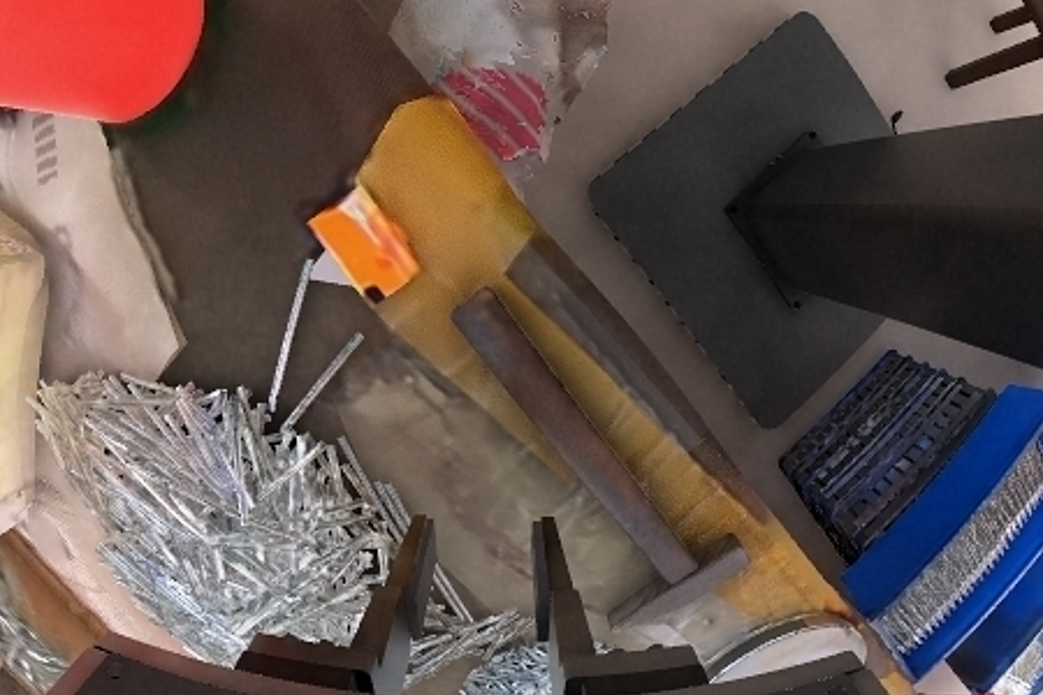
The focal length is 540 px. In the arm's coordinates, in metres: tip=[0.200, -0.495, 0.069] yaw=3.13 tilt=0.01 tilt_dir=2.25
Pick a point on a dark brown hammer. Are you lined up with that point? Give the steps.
Dark brown hammer: pixel (538, 394)
Spot straight below the gripper: (488, 461)
Error right in the image ≈ 0.020 m
Error up in the image ≈ 0.034 m
Image right, in the arm's axes = (cos(yaw), sin(yaw)) = (cos(3.13), sin(3.13)) = (-1.000, 0.012)
Image up, in the arm's axes = (-sin(yaw), cos(yaw)) = (-0.012, -1.000)
Move = error right * image right + error up * image up = 0.020 * (-1.000, 0.012) + 0.034 * (-0.012, -1.000) = (-0.020, -0.034) m
Goal = tip + move = (0.200, -0.495) + (-0.020, -0.034) = (0.180, -0.529) m
Distance to move = sqrt((-0.020)^2 + (-0.034)^2) = 0.039 m
Lined up (within 0.02 m)? 0.039 >= 0.02, so no
